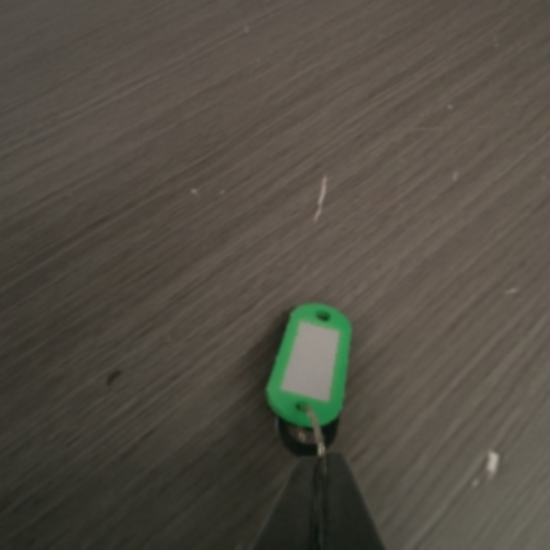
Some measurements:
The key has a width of 2.2 cm.
